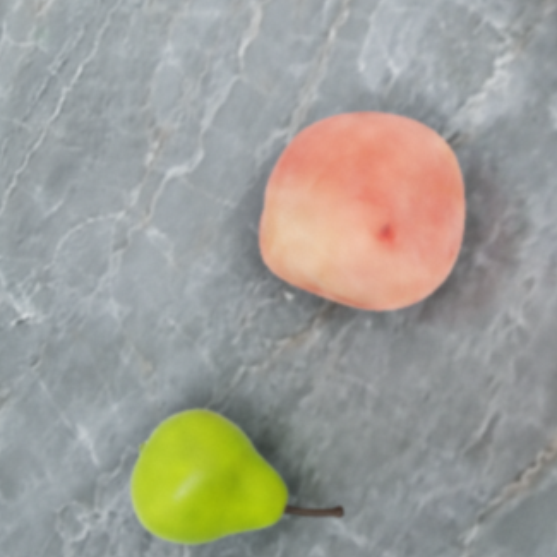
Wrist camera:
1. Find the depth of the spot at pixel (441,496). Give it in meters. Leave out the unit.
0.230
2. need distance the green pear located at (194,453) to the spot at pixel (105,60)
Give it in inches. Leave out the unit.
4.4
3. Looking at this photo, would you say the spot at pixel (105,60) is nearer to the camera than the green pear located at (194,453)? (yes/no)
No
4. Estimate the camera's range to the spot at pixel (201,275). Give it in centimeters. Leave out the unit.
26.5
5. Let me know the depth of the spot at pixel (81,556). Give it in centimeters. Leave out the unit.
27.4
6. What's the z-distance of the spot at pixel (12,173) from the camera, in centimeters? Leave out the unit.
29.7
